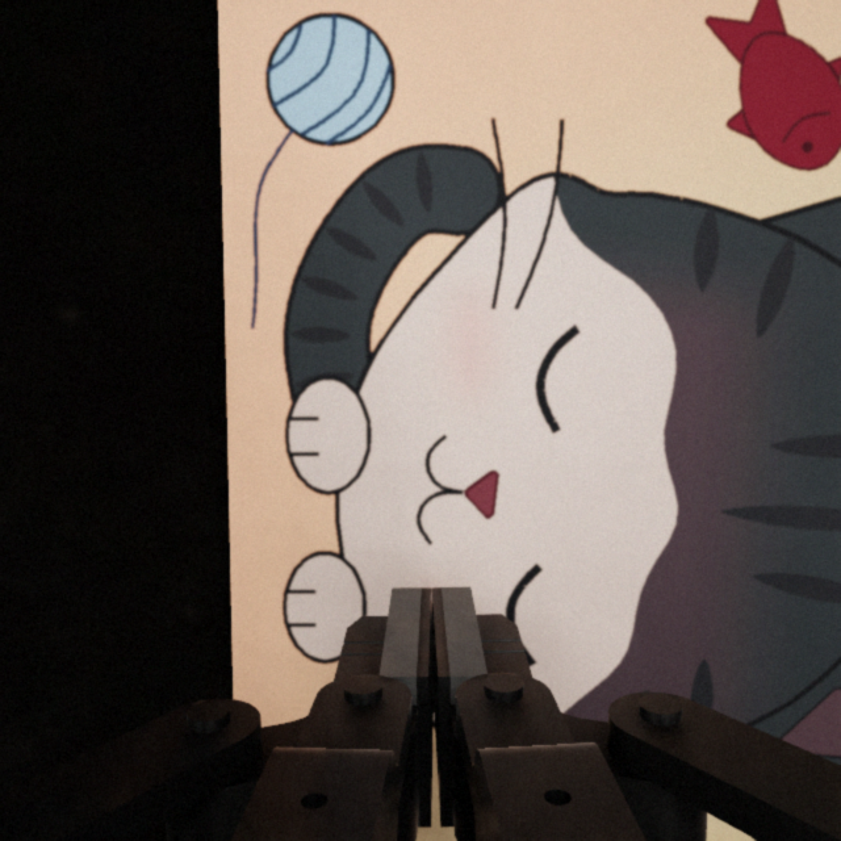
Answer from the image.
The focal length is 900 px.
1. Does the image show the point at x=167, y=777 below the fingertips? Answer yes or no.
Yes
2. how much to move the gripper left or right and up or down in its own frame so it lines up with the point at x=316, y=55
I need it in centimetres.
2.4 cm to the left / 10.8 cm up
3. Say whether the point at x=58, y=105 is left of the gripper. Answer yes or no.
Yes
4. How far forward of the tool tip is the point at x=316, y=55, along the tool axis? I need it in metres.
0.057 m
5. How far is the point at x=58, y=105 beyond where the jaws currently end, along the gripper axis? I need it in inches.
2.3 in
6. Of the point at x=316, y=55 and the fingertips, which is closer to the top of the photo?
The point at x=316, y=55
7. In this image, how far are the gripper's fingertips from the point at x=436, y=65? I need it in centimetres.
12.0 cm
